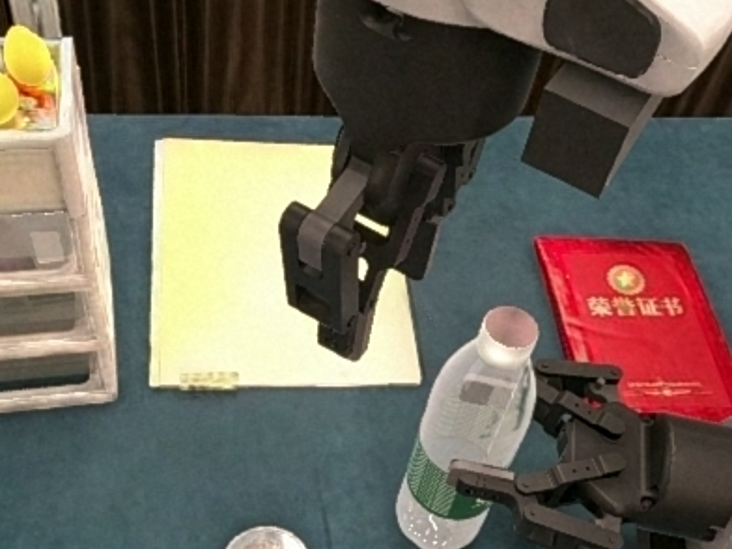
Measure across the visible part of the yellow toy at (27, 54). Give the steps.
Real span ≈ 3.5 cm
Edge pixels: (27, 28), (27, 85)
Span in pixels = 85 - 28 = 57 px
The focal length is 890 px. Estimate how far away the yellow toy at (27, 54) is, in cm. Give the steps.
Distance from the camera = focal length × real span / span in pixels = 890 × 3.5 / 57 = 54.6 cm
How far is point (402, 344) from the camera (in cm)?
74.4
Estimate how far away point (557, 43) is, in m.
0.237
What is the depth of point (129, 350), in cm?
70.1
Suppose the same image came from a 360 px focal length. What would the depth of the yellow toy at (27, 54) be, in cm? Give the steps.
Distance from the camera = focal length × real span / span in pixels = 360 × 3.5 / 57 = 22.1 cm
